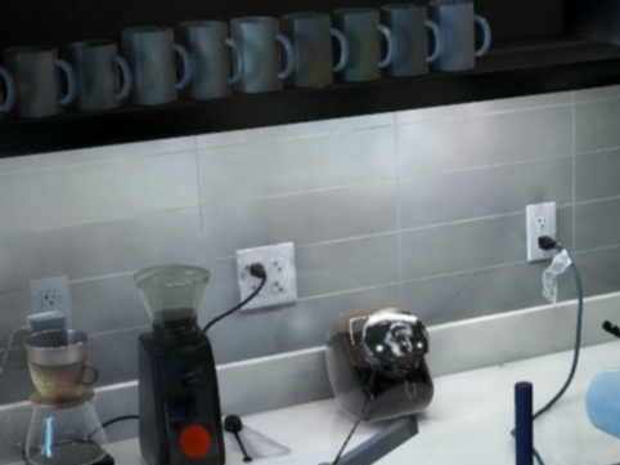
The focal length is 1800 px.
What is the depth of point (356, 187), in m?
3.416
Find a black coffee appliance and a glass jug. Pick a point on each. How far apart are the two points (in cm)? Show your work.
Black coffee appliance: pixel (169, 376), depth: about 306.7 cm
Glass jug: pixel (73, 428), depth: about 306.0 cm
Offset in the image plane: about 18.3 cm
Depth offset = 306.7 - 306.0 = 0.7 cm
Total distance = sqrt(offset in the image plane^2 + depth offset^2) = sqrt(18.3^2 + 0.7^2) = 18.3 cm
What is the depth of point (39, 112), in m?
2.748
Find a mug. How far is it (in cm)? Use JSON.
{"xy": [367, 53], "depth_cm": 300.1}
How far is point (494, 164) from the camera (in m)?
3.558
